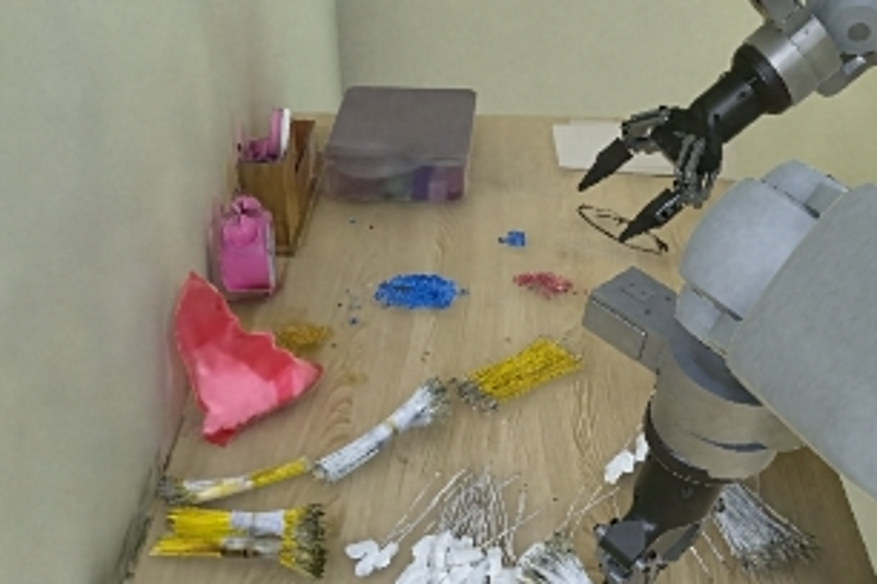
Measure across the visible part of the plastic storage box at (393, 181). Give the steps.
True span ≈ 17.3 cm
Edges: (327, 181), (466, 181)
Apparent span = 466 - 327 = 139 px
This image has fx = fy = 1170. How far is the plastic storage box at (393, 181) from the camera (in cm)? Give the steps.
Distance = focal length * true span / apparent span = 1170 * 17.3 / 139 = 145.6 cm
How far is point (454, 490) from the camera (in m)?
1.016
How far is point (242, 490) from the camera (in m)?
1.018
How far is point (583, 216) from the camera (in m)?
1.407
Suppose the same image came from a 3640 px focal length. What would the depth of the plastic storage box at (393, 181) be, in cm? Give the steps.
Distance = focal length * true span / apparent span = 3640 * 17.3 / 139 = 453.0 cm
